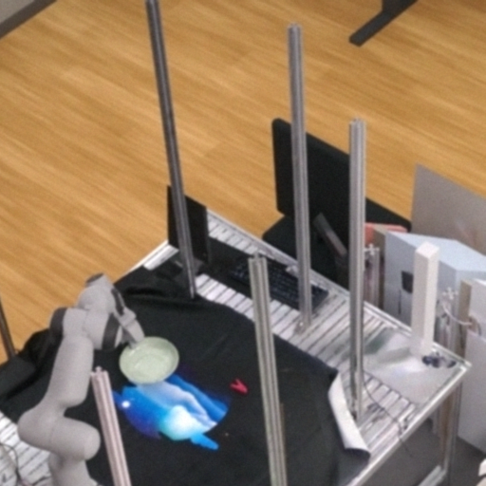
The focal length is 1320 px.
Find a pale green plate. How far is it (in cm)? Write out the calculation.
Position in the image: (157, 354)
Endpoints: (123, 373), (175, 348)
Apparent size = √((175 - 123)² + (373 - 348)²) = 58 px
Actual size ≈ 19.8 cm
Distance = focal length · actual size / apparent size = 1320 · 19.8 / 58 = 450.6 cm
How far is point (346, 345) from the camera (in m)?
4.475
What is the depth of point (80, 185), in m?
6.233
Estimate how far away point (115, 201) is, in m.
6.137
